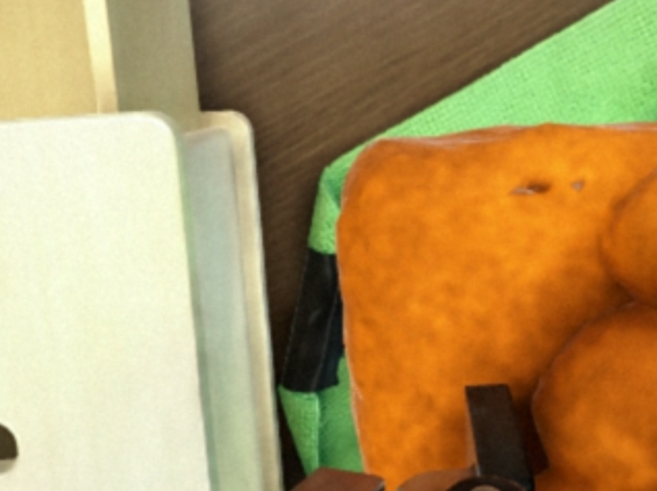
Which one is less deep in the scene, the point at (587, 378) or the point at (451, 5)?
the point at (587, 378)
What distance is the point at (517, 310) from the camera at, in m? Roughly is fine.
around 0.17 metres
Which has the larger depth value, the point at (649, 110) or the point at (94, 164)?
the point at (649, 110)
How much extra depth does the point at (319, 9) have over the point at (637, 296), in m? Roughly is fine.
around 0.15 metres
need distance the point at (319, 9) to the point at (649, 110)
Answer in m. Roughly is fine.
around 0.11 metres
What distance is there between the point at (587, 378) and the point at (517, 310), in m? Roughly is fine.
around 0.02 metres
